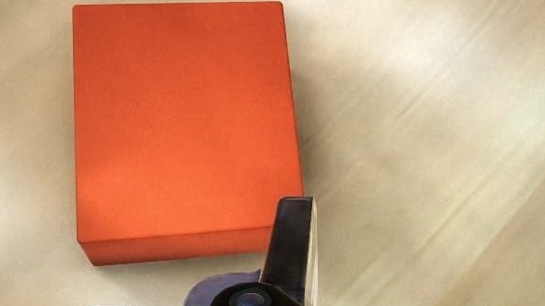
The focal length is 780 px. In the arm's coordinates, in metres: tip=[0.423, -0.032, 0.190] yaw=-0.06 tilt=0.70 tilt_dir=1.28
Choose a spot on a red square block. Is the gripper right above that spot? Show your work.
Red square block: at (161, 189)
Where the gripper would land: (382, 288)
Gap right in the picture ≈ -0.074 m
Gap up in the picture ≈ 0.021 m
Picture right, in the arm's axes = (cos(yaw), sin(yaw)) = (cos(-0.06), sin(-0.06)) = (0.998, -0.060)
Picture up, in the arm's axes = (-sin(yaw), cos(yaw)) = (0.060, 0.998)
Move = gap right × picture right + gap up × picture up = -0.074 × (0.998, -0.060) + 0.021 × (0.060, 0.998) = (-0.073, 0.025) m
Target = tip + move = (0.423, -0.032) + (-0.073, 0.025) = (0.350, -0.007) m
Length of the move = √((-0.073)² + 0.025²) = 0.077 m
Lined up (within 0.02 m)? 0.077 ≥ 0.02, so no
